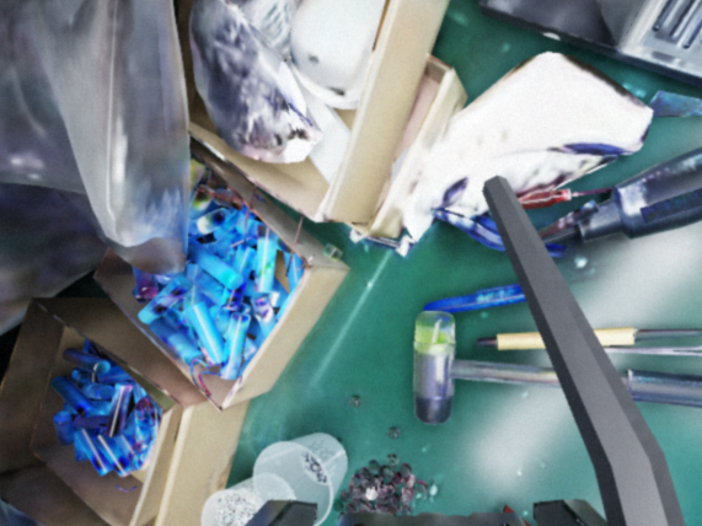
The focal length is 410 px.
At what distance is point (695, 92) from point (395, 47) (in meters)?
0.184

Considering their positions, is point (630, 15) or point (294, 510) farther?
point (630, 15)

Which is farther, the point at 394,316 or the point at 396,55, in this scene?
the point at 394,316

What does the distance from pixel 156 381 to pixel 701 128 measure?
0.417 metres

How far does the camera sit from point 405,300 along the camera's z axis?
317 millimetres

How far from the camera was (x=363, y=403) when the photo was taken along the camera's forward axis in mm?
333

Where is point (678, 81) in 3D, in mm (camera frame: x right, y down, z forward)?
(204, -111, 235)

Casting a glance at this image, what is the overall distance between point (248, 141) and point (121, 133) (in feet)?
0.401

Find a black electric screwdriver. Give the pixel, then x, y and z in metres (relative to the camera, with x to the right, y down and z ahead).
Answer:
[674, 182], at (0.179, -0.043, 0.202)

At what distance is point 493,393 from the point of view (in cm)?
28.3

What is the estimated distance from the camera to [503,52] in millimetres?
285

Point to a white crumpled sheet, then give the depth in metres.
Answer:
[537,132], 0.259 metres

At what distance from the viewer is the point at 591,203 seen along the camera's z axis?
228 mm

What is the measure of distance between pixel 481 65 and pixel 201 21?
190mm

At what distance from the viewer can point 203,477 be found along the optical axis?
0.367 m

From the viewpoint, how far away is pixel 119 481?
0.438 meters

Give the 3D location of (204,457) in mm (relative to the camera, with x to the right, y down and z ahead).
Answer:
(-117, 169, 359)

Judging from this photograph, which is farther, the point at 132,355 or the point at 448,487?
the point at 132,355

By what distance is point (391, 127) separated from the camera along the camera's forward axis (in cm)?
26.9
